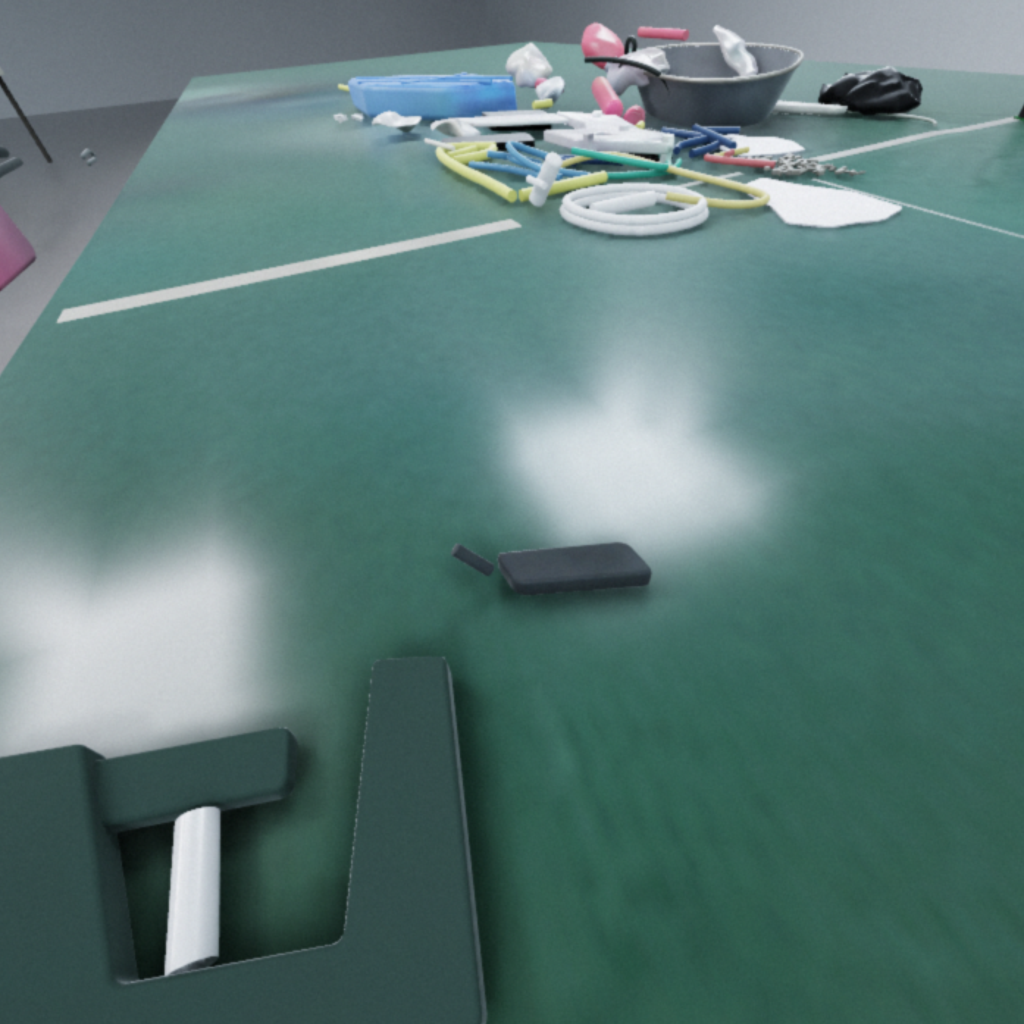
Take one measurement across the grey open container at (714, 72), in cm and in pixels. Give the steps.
True size ≈ 22.3 cm
Edge pixels: (607, 75), (791, 77)
Size in the image = √((791 − 607)² + (77 − 75)²) = 184 px
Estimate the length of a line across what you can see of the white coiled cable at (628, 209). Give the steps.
True size ≈ 10.8 cm
Edge pixels: (559, 209), (708, 209)
Size in the image = 708 − 559 = 149 px
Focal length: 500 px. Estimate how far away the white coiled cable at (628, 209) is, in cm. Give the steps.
Depth = focal length × true size / size in the image = 500 × 10.8 / 149 = 36.2 cm
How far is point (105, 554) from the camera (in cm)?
16.8
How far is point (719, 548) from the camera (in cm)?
15.5
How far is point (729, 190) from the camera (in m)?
0.42
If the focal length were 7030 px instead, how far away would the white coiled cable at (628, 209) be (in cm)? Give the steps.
Depth = focal length × true size / size in the image = 7030 × 10.8 / 149 = 509.6 cm
